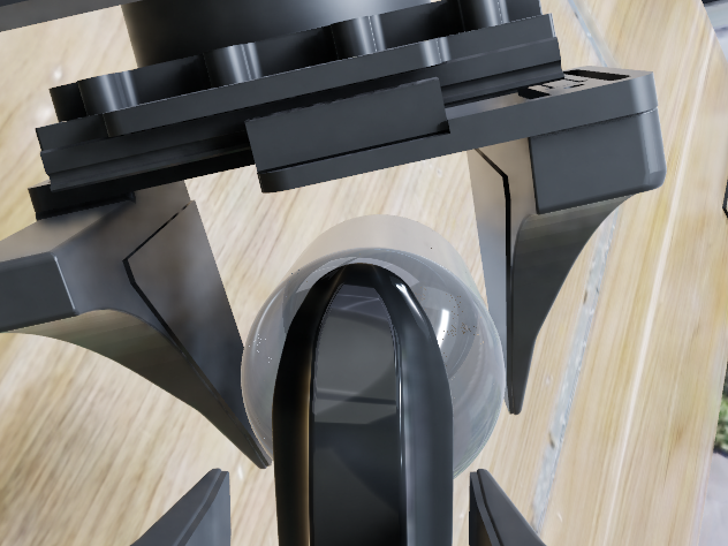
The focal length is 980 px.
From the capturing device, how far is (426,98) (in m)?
0.142

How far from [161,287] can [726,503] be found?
2.492 feet

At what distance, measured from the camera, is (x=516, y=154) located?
0.158 metres

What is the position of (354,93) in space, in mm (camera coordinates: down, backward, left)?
(-27, -147, 1)

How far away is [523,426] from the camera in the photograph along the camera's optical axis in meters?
0.609

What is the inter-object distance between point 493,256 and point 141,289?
0.077 m

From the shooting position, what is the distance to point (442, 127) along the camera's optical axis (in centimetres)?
14.3

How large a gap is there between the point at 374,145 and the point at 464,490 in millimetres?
437

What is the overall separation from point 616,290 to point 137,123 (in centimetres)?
63.3

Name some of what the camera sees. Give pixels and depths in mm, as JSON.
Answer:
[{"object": "black spray nozzle", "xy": [348, 468], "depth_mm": 149}]

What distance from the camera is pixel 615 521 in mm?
702

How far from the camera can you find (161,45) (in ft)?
0.551

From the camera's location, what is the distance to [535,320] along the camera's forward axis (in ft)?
0.687

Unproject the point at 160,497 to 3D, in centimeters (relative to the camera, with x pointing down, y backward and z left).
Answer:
(8.8, -38.7, 8.0)

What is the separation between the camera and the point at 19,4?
0.094 metres
